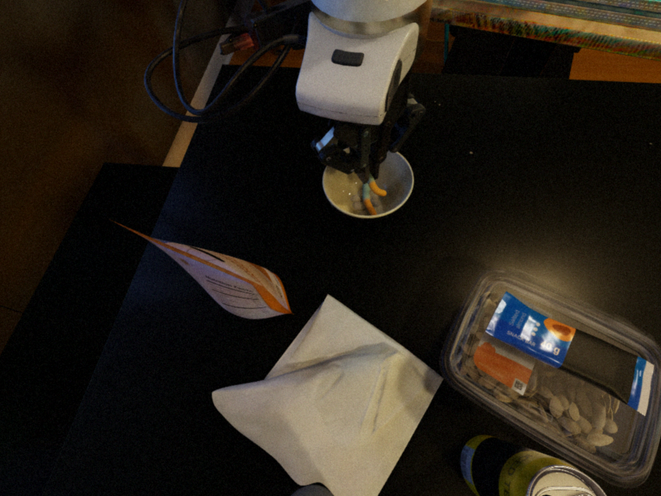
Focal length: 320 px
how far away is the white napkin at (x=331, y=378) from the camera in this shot 35 centimetres
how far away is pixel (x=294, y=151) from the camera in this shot 52 centimetres
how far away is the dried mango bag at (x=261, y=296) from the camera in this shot 28 centimetres
